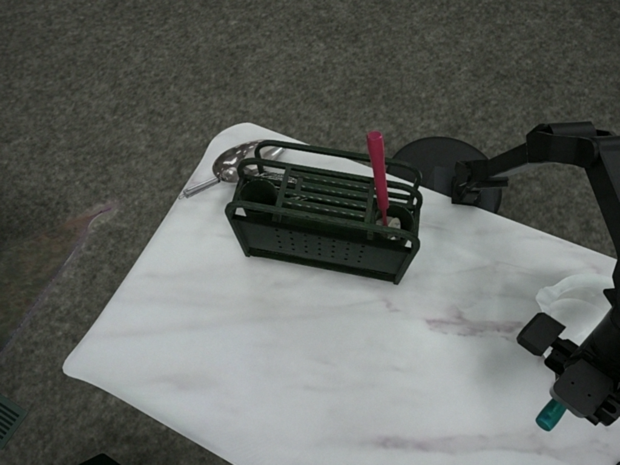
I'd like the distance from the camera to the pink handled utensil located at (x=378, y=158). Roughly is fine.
about 61 centimeters
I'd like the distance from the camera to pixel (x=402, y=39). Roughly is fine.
about 214 centimeters
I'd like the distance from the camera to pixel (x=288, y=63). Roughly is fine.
about 209 centimeters
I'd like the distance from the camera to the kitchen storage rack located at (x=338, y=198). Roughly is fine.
about 67 centimeters
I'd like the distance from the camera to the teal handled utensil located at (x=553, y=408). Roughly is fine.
about 58 centimeters
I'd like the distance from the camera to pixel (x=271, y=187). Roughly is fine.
about 77 centimeters
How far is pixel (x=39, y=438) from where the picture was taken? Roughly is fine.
about 141 centimeters
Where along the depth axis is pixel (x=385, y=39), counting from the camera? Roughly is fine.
about 214 centimeters
